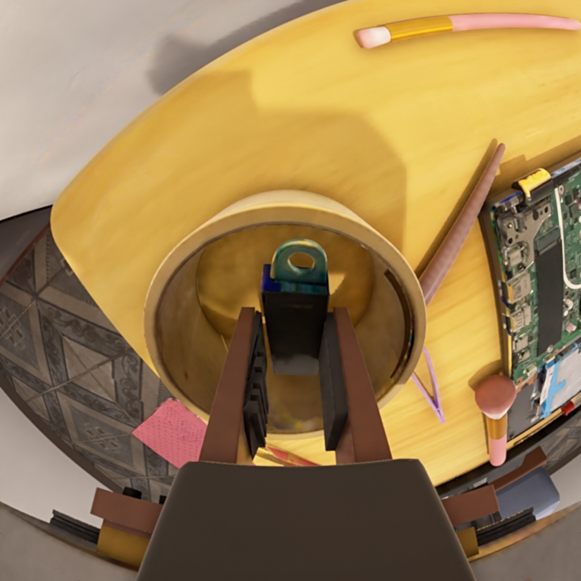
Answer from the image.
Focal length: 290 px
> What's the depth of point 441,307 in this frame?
13.5 centimeters.
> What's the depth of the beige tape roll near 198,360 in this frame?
11.2 centimeters.
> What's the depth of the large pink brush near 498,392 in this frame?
14.1 centimeters.
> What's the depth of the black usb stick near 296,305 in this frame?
8.0 centimeters.
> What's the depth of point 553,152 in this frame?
9.6 centimeters.
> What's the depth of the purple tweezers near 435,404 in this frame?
16.0 centimeters.
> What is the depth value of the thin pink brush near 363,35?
7.6 centimeters.
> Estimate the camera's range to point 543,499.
62.7 centimeters.
